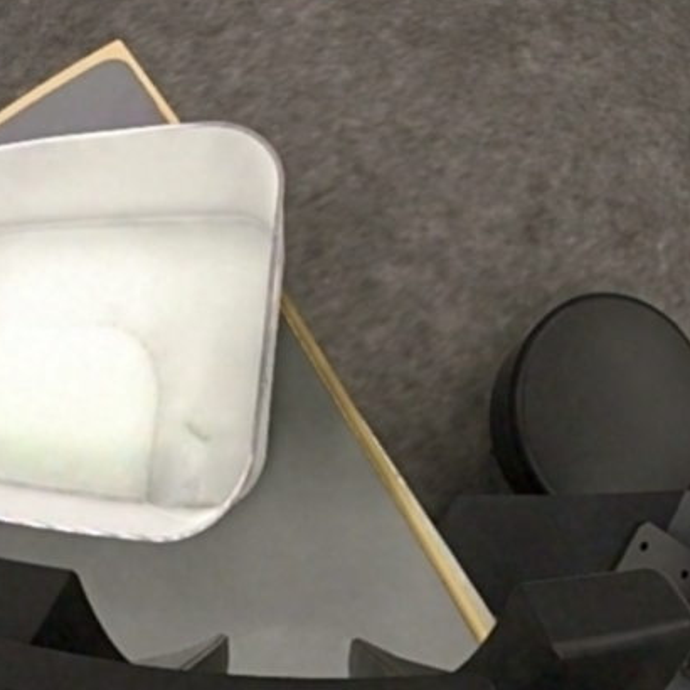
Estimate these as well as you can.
Prompt: Approach-axis distance from fingertips to the spot at pixel <238, 638>, please.
Response: 0.104 m

Prompt: What's the sideways correction so the jaws line up with the spot at pixel <202, 327>?
Response: left: 0.059 m

Prompt: Determine the left-right offset of the spot at pixel <238, 638> from the fingertips.
Response: left: 0.032 m

Prompt: how far till the fingertips are even with the spot at pixel <202, 327>
Response: 0.210 m

